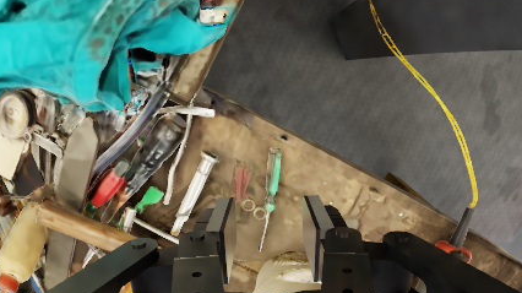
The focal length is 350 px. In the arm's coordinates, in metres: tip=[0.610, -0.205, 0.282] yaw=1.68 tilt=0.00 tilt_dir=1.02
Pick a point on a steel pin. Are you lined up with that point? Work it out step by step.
Steel pin: pixel (215, 158)
Where the gripper would land: (266, 138)
Offset right in the picture ≈ -0.048 m
Offset up in the picture ≈ -0.016 m
Picture right, in the arm's axes = (cos(yaw), sin(yaw)) = (cos(1.68), sin(1.68)) = (-0.109, 0.994)
Picture up, in the arm's axes = (-sin(yaw), cos(yaw)) = (-0.994, -0.109)
Move = offset right · picture right + offset up · picture up = -0.048 · (-0.109, 0.994) + (-0.016) · (-0.994, -0.109) = (0.021, -0.046) m
New position = tip + move = (0.610, -0.205) + (0.021, -0.046) = (0.631, -0.251) m
Distance to move = √(0.021² + (-0.046)²) = 0.051 m
Lined up (within 0.02 m)? 0.051 ≥ 0.02, so no
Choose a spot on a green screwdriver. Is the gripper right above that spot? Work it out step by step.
Green screwdriver: pixel (271, 168)
Where the gripper would land: (266, 138)
Offset right in the picture ≈ 0.004 m
Offset up in the picture ≈ -0.028 m
Picture right, in the arm's axes = (cos(yaw), sin(yaw)) = (cos(1.68), sin(1.68)) = (-0.109, 0.994)
Picture up, in the arm's axes = (-sin(yaw), cos(yaw)) = (-0.994, -0.109)
Move = offset right · picture right + offset up · picture up = 0.004 · (-0.109, 0.994) + (-0.028) · (-0.994, -0.109) = (0.027, 0.007) m
New position = tip + move = (0.610, -0.205) + (0.027, 0.007) = (0.637, -0.198) m
Distance to move = √(0.027² + 0.007²) = 0.028 m
Lined up (within 0.02 m)? 0.028 ≥ 0.02, so no
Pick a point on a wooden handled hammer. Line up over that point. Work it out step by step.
Wooden handled hammer: pixel (58, 213)
Where the gripper would land: (266, 138)
Offset right in the picture ≈ -0.193 m
Offset up in the picture ≈ -0.050 m
Picture right, in the arm's axes = (cos(yaw), sin(yaw)) = (cos(1.68), sin(1.68)) = (-0.109, 0.994)
Picture up, in the arm's axes = (-sin(yaw), cos(yaw)) = (-0.994, -0.109)
Move = offset right · picture right + offset up · picture up = -0.193 · (-0.109, 0.994) + (-0.050) · (-0.994, -0.109) = (0.071, -0.186) m
New position = tip + move = (0.610, -0.205) + (0.071, -0.186) = (0.681, -0.391) m
Distance to move = √(0.071² + (-0.186)²) = 0.199 m
Lined up already (within 0.02 m)? 0.199 ≥ 0.02, so no
